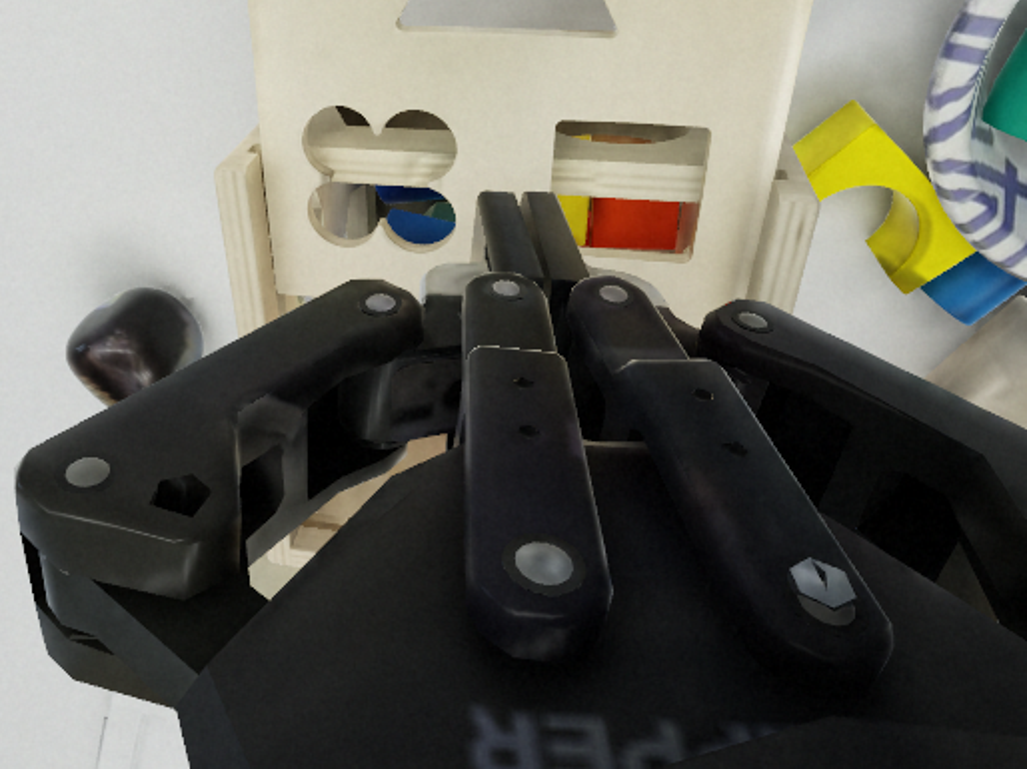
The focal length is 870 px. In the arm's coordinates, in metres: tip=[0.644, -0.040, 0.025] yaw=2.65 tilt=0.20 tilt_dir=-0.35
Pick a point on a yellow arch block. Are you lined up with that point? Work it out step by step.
Yellow arch block: pixel (934, 244)
Where the gripper would land: (523, 156)
Offset right in the image ≈ 0.143 m
Offset up in the image ≈ -0.051 m
Image right, in the arm's axes = (cos(yaw), sin(yaw)) = (cos(2.65), sin(2.65)) = (-0.882, 0.472)
Image up, in the arm's axes = (-sin(yaw), cos(yaw)) = (-0.472, -0.882)
Move = offset right × image right + offset up × image up = 0.143 × (-0.882, 0.472) + (-0.051) × (-0.472, -0.882) = (-0.102, 0.112) m
Target = tip + move = (0.644, -0.040) + (-0.102, 0.112) = (0.542, 0.072) m
Length of the move = √((-0.102)² + 0.112²) = 0.151 m
Lined up (within 0.02 m)? 0.151 ≥ 0.02, so no
